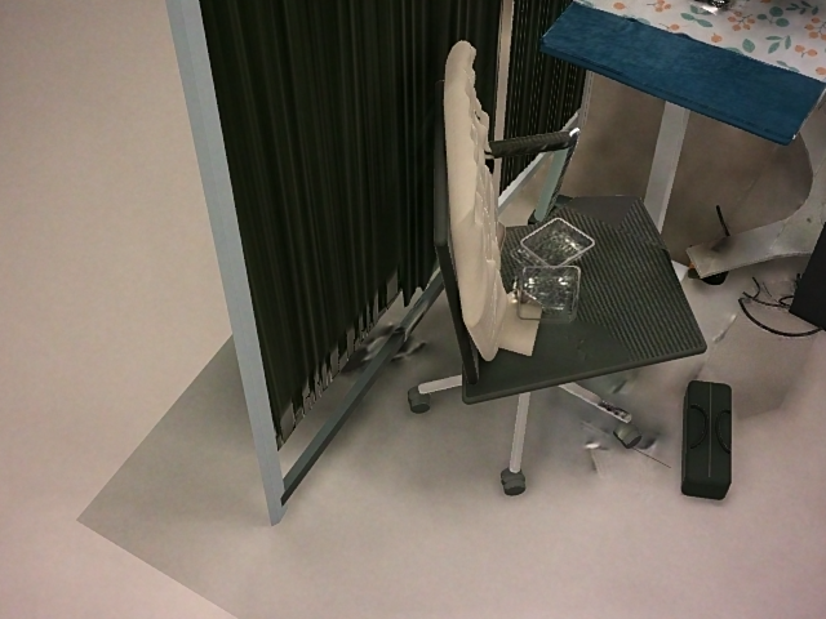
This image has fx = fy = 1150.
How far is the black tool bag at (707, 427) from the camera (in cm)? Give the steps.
Actual span ~ 28.5 cm
Edges: (705, 498), (709, 381)
Span in pixels = sqrt((709 - 705)**2 + (498 - 381)**2) = 117 px
Depth = focal length * actual span / span in pixels = 1150 * 28.5 / 117 = 280.1 cm
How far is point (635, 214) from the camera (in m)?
2.639
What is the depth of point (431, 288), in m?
2.943
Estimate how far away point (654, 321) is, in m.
2.459
